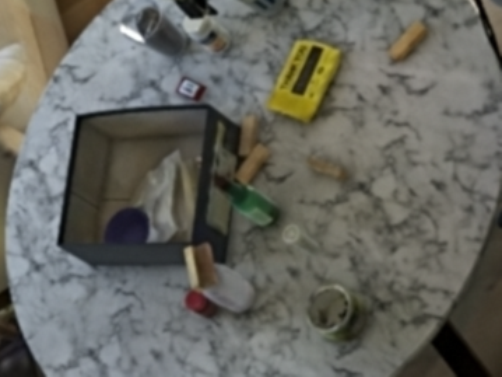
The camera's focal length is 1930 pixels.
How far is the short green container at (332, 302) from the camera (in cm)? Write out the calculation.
Actual span ~ 10.4 cm
Edges: (310, 294), (362, 332)
Apparent span = sqrt((362 - 310)**2 + (332 - 294)**2) = 64 px
Distance = focal length * actual span / apparent span = 1930 * 10.4 / 64 = 313.6 cm
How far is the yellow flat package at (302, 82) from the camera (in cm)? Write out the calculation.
Actual span ~ 14.3 cm
Edges: (287, 114), (321, 44)
Apparent span = sqrt((321 - 287)**2 + (114 - 44)**2) = 78 px
Distance = focal length * actual span / apparent span = 1930 * 14.3 / 78 = 353.8 cm
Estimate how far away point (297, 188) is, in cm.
339.9
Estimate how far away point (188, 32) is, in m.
3.576
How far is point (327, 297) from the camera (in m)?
3.247
